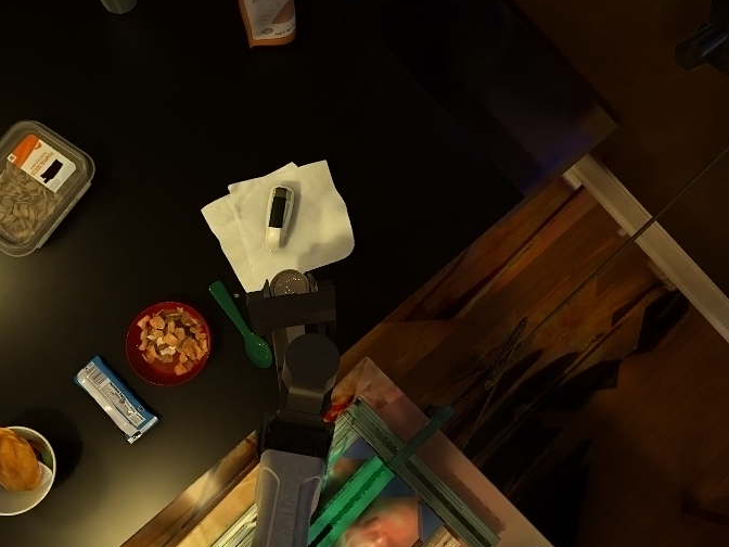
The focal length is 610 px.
Give me the depth of the clear plastic food container located at (8, 176). [cm] Return JSON. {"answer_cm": 86.9}
From the clear plastic food container located at (8, 176), how far is pixel (277, 172)? [cm] Return JSON. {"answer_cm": 39.3}
Let me know the depth of pixel (38, 443). [cm] Return JSON. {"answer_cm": 84.8}
Any idea how far the flat oval food located at (16, 457) is from the white scrub brush located at (280, 198)? [cm] Return JSON. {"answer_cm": 51.0}
